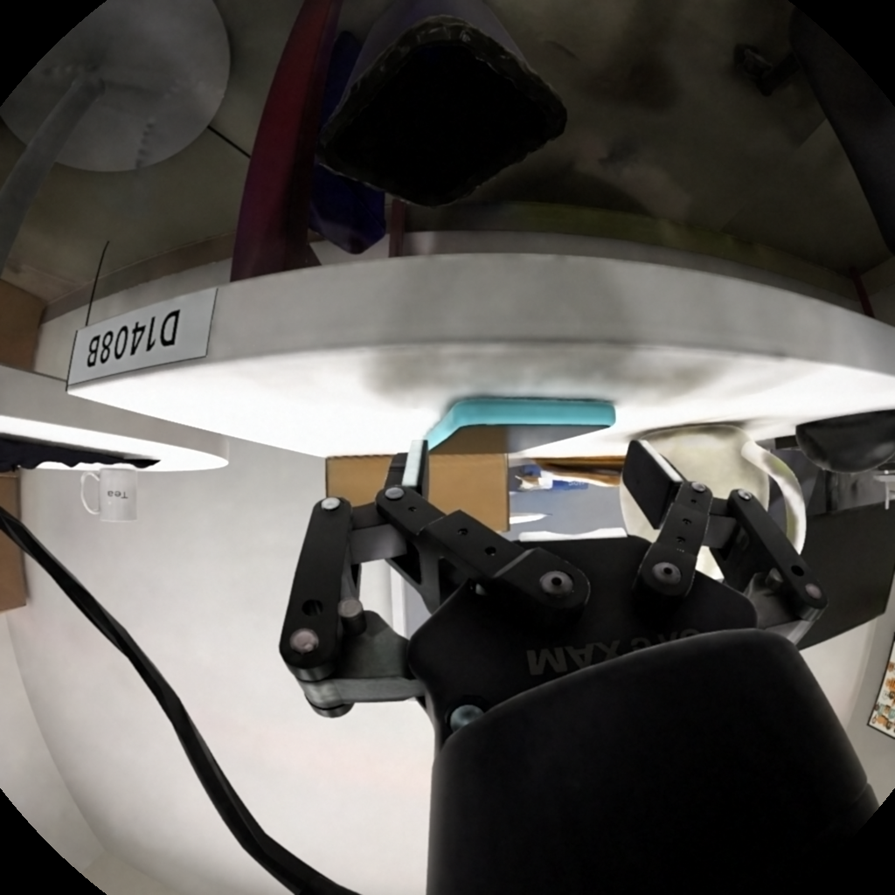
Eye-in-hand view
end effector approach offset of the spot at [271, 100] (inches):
5.8
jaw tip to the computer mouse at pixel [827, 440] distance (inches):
9.4
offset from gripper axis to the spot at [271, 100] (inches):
left: 6.9, then up: 9.2
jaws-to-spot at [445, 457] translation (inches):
left: 1.5, then down: 4.0, then forward: 7.1
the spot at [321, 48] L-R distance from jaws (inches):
left: 5.9
